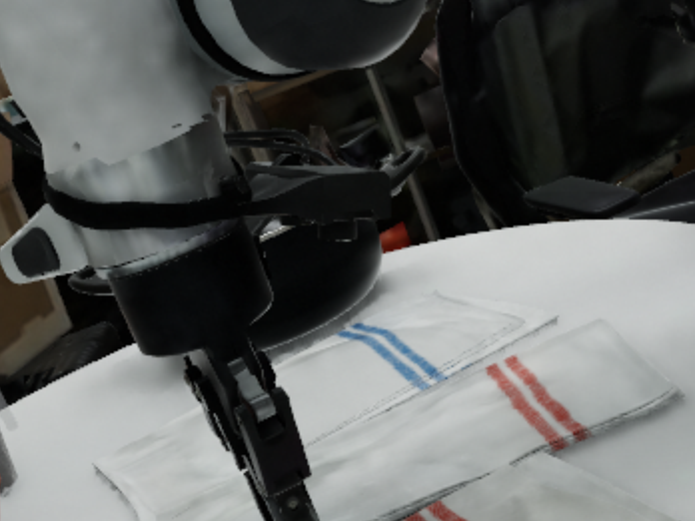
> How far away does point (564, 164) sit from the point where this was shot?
approx. 1918 mm
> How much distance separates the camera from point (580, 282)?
approx. 926 mm
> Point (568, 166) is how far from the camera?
approx. 1971 mm
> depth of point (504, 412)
approx. 734 mm
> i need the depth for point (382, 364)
approx. 905 mm
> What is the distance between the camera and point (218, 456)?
approx. 847 mm
